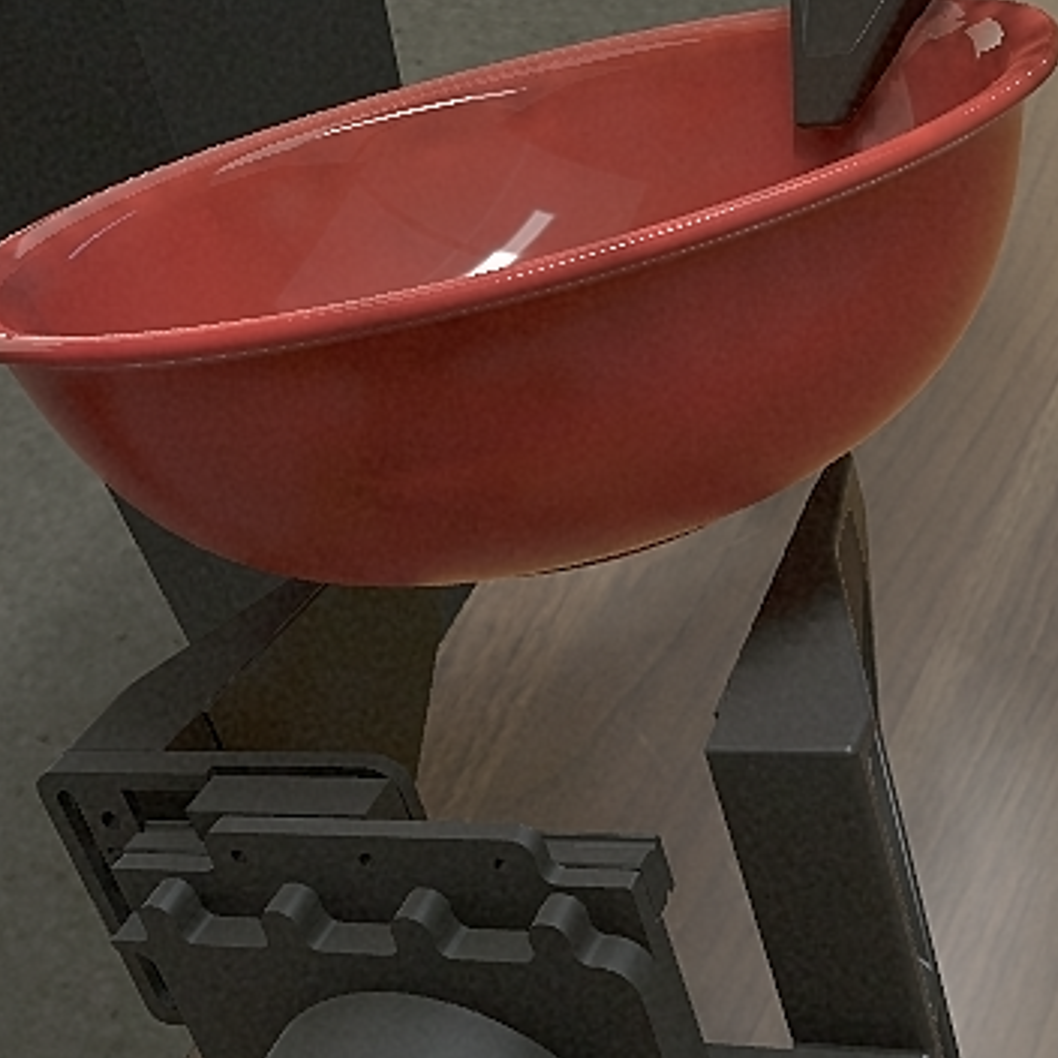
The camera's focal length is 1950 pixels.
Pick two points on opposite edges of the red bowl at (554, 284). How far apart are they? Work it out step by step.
Actual size ≈ 12.4 cm
Edge pixels: (60, 435), (1012, 197)
Apparent size = √((1012 - 60)² + (435 - 197)²) = 981 px
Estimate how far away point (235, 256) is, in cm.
33.2
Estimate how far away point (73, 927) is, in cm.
131.8
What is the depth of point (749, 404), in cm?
23.4
